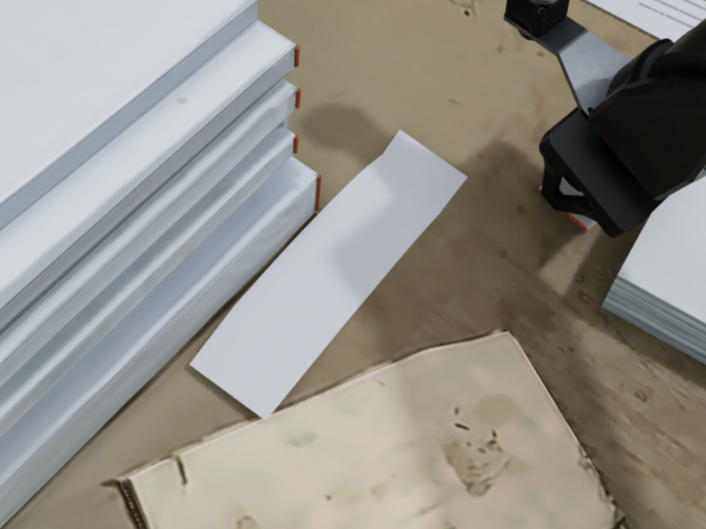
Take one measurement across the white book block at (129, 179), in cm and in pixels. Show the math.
True span ~ 2.9 cm
Edge pixels: (102, 149), (148, 200)
Span in the image = sqrt((148 - 102)**2 + (200 - 149)**2) = 69 px
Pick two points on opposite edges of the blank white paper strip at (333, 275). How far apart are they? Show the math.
True span ~ 5.5 cm
Edge pixels: (292, 240), (364, 301)
Span in the image = sqrt((364 - 292)**2 + (301 - 240)**2) = 94 px
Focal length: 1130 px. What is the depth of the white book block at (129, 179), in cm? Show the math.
Depth = focal length * true span / span in the image = 1130 * 2.9 / 69 = 47.5 cm
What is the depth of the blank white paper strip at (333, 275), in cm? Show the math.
Depth = focal length * true span / span in the image = 1130 * 5.5 / 94 = 66.1 cm
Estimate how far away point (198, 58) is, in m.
0.513
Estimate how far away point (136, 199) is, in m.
0.487
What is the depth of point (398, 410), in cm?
59.3
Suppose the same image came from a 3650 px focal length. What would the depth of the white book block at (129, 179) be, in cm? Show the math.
Depth = focal length * true span / span in the image = 3650 * 2.9 / 69 = 153.4 cm
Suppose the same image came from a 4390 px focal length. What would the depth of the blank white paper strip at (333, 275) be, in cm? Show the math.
Depth = focal length * true span / span in the image = 4390 * 5.5 / 94 = 256.9 cm
